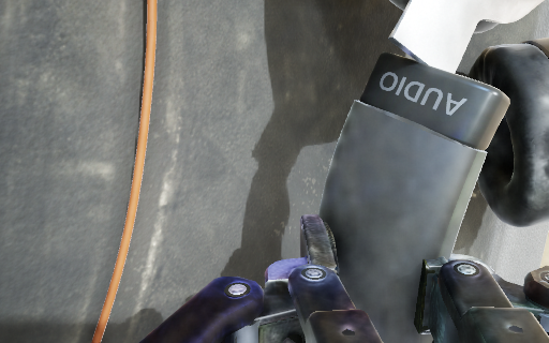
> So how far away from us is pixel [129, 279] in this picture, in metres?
Around 0.175 m.
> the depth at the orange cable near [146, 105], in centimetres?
15.9 cm or so.
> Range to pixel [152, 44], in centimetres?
The camera is 15.5 cm from pixel [152, 44].
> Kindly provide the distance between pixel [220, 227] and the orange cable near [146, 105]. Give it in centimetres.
Straight line: 6.3 cm.
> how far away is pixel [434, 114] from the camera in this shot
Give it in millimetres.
Its depth is about 130 mm.
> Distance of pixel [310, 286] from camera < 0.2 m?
Yes
